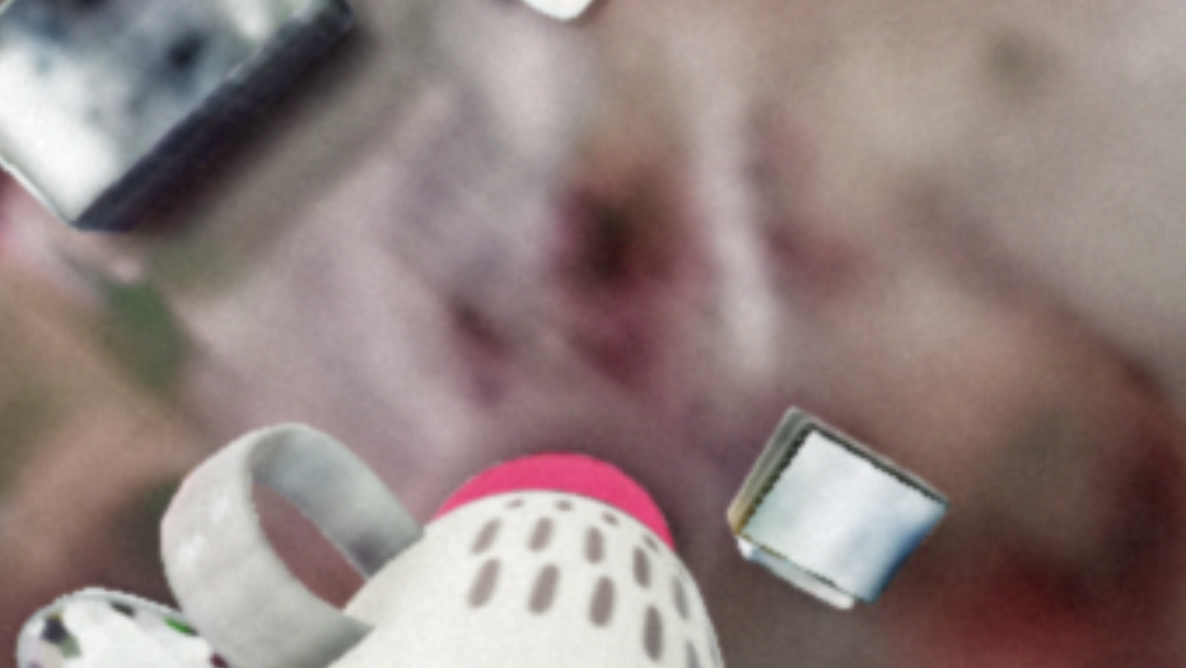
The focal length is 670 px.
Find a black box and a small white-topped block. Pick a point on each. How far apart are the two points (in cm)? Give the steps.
Black box: at (120, 57), depth: about 19.5 cm
Small white-topped block: at (816, 470), depth: about 19.7 cm
Offset in the image plane: about 23.7 cm
Depth offset = 19.7 - 19.5 = 0.2 cm
Straight-line distance = sqrt(offset in the image plane^2 + depth offset^2) = sqrt(23.7^2 + 0.2^2) = 23.7 cm
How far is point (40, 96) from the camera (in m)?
0.19
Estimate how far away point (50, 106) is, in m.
0.20
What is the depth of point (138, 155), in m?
0.20
